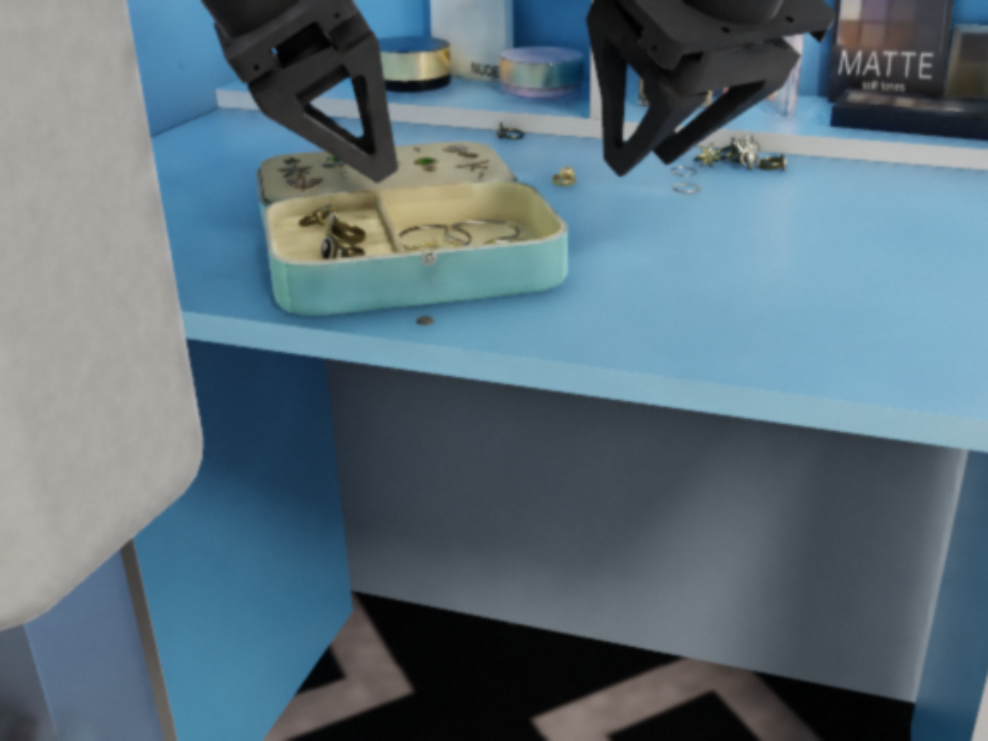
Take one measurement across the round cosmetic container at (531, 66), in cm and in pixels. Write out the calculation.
Actual size ≈ 7.1 cm
Edges: (500, 66), (584, 66)
Size in the image = 584 - 500 = 84 px
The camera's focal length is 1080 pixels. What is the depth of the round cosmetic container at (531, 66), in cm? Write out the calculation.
Depth = focal length · actual size / size in the image = 1080 · 7.1 / 84 = 91.3 cm
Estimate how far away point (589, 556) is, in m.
1.284
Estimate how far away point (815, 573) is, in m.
1.205
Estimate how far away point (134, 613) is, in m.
0.958
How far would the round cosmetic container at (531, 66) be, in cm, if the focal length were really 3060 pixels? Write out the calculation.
Depth = focal length · actual size / size in the image = 3060 · 7.1 / 84 = 258.6 cm
